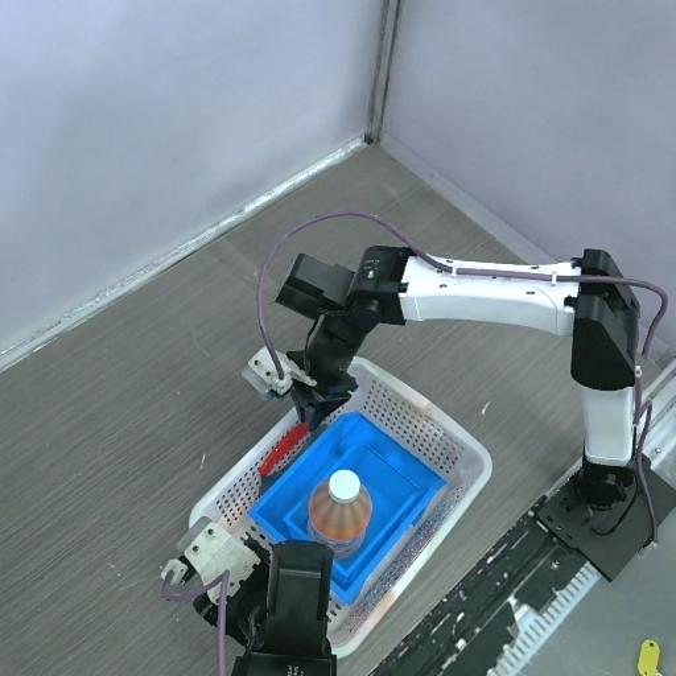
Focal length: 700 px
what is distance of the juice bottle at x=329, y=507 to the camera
84.1 cm

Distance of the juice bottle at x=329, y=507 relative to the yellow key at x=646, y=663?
47.6 cm

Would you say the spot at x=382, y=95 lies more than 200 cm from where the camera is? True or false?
false

